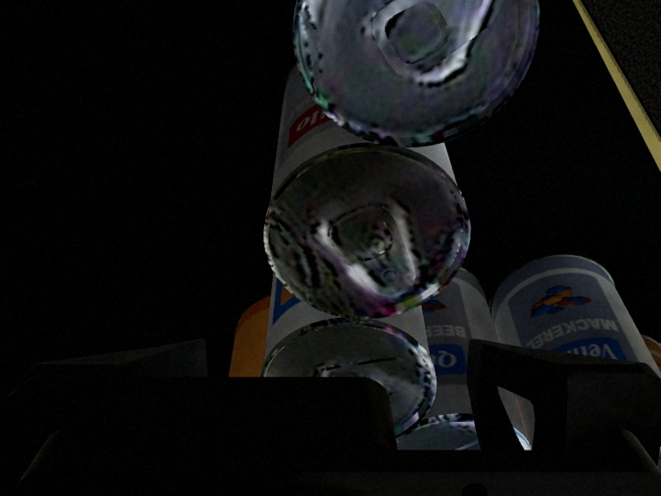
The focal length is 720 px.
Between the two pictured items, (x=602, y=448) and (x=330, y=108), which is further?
(x=330, y=108)

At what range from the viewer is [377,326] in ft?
0.662

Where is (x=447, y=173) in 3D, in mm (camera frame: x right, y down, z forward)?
(29, -18, 177)

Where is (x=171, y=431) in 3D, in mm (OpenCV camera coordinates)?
(-27, 31, 123)

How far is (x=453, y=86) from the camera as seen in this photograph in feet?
0.540

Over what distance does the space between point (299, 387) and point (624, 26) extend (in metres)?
0.990

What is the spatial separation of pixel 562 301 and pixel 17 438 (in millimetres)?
202

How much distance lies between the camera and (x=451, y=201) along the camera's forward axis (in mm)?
182

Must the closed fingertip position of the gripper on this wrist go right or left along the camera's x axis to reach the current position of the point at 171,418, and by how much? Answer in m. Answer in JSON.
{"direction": "left", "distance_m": 0.030}

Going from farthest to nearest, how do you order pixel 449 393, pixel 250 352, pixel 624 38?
pixel 624 38
pixel 250 352
pixel 449 393

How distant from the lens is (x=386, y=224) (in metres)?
0.184

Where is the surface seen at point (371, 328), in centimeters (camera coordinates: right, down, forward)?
(1.2, 2.3, 20.6)

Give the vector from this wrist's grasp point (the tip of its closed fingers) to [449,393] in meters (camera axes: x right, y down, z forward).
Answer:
(0.037, 0.014, 0.018)

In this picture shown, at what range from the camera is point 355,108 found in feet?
0.548

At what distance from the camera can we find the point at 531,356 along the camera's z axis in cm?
15.6

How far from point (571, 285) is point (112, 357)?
18.6cm

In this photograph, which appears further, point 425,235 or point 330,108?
point 425,235

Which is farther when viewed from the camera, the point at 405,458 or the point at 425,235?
the point at 425,235

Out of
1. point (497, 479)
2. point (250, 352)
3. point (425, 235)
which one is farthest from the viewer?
point (250, 352)

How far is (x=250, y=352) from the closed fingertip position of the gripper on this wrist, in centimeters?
7.2

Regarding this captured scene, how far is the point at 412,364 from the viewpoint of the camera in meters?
0.213

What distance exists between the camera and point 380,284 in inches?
7.68

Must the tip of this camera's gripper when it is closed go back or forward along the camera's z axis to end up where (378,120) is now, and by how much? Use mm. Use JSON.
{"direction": "back", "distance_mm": 46}

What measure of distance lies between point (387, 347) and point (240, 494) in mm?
105

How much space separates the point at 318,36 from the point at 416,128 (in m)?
0.032

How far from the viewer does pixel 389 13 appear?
154mm

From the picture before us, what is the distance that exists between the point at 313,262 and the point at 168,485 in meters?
0.091
